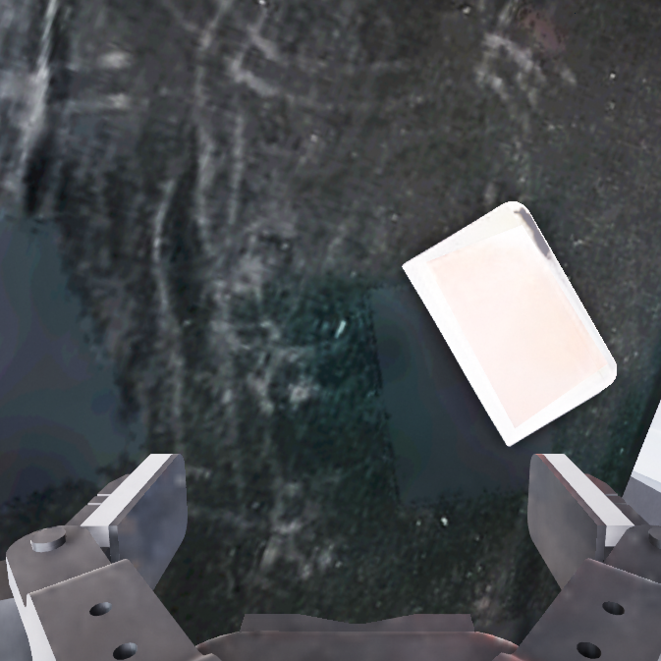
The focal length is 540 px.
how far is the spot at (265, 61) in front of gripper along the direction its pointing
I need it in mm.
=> 232 millimetres.
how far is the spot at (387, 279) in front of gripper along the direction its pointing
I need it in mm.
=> 209 millimetres.
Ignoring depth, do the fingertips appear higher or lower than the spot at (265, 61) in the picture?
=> Lower.
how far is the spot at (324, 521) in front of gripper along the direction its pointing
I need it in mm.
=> 186 millimetres.
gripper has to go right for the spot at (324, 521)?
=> No.
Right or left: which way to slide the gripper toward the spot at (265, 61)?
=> Left.
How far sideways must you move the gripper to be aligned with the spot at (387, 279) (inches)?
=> 0.7 inches right.
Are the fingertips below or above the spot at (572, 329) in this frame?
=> Below.
